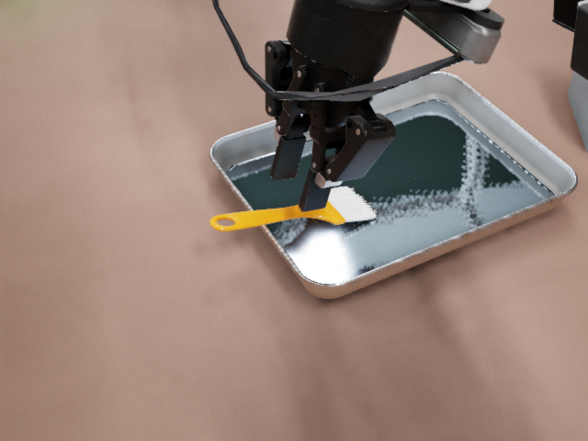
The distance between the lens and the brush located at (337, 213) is 70 cm.
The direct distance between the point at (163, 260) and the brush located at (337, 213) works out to 15 cm.
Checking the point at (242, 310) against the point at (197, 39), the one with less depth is the point at (242, 310).
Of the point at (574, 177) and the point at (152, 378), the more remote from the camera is the point at (574, 177).
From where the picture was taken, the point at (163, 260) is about 69 cm away.
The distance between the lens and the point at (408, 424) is 58 cm.
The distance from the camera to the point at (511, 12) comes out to 98 cm.
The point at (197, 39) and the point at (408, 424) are 52 cm apart.
